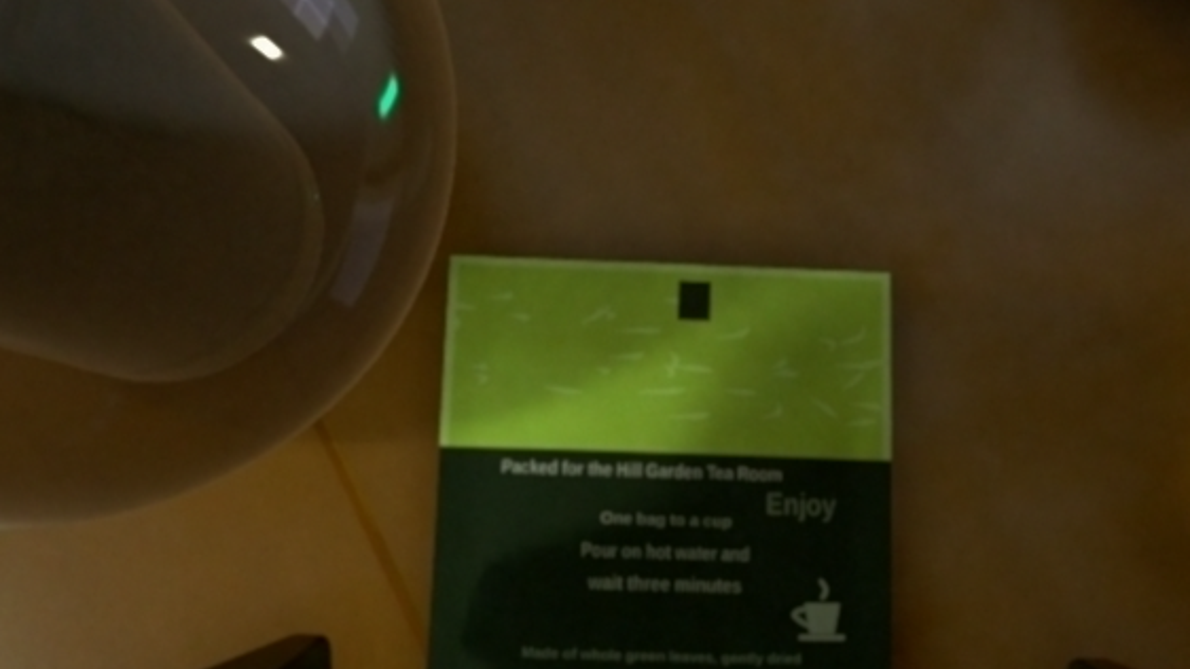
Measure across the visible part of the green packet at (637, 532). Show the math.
Actual size: about 6.4 cm
Edges: (434, 528), (890, 537)
Apparent size = sqrt((890 - 434)^2 + (537 - 528)^2) = 456 px
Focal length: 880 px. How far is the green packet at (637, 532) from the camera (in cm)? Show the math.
Depth = focal length * actual size / apparent size = 880 * 6.4 / 456 = 12.4 cm
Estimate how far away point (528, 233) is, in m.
0.133
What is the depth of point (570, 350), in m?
0.127
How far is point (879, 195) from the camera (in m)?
0.136
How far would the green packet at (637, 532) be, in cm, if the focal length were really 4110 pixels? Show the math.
Depth = focal length * actual size / apparent size = 4110 * 6.4 / 456 = 57.7 cm
